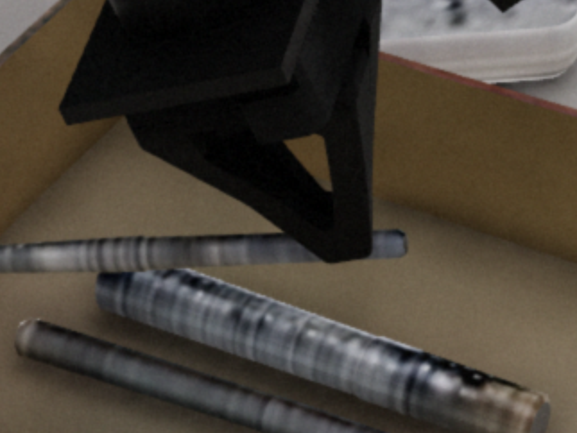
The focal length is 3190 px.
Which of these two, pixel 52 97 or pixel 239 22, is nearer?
pixel 239 22

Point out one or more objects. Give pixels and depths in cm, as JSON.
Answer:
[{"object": "thin grey rod", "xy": [33, 262], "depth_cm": 95.0}, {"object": "dark slim rod", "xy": [77, 358], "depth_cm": 99.6}]

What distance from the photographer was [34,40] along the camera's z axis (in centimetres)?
103.2

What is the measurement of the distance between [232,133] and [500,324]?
16.6 centimetres

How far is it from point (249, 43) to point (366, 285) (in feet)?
0.692

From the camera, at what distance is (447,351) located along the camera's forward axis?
3.303 ft

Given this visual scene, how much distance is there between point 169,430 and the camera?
98.5cm

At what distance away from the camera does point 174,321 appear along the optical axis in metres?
1.004

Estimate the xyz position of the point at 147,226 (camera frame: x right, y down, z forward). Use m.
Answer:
(-0.046, 0.003, 1.057)

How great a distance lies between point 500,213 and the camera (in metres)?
1.037

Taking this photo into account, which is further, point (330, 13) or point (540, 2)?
point (540, 2)

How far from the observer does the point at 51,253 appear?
948mm

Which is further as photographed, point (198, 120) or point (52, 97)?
point (52, 97)

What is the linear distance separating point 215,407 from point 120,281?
57mm

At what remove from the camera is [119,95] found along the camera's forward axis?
2.754ft

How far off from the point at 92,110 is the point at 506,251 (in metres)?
0.236

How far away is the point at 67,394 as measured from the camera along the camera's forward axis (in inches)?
39.32

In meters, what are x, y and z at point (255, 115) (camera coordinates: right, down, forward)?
(-0.009, -0.027, 0.841)
